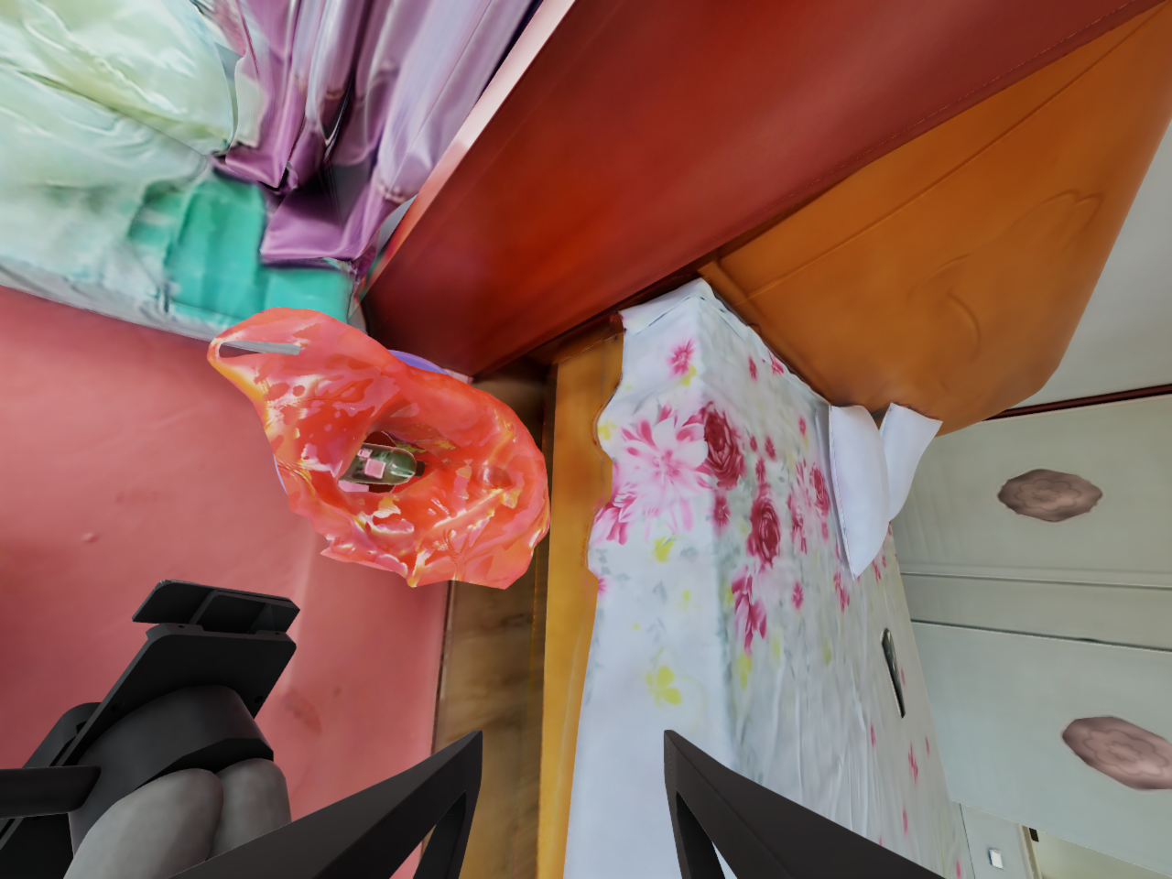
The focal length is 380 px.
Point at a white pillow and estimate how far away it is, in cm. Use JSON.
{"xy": [848, 452], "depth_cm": 99.1}
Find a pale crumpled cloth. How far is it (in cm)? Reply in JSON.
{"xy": [47, 186], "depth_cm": 44.2}
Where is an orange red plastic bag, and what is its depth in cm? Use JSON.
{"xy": [434, 416], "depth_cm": 52.6}
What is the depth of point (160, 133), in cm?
51.7
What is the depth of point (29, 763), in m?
0.165
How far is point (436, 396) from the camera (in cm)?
49.7
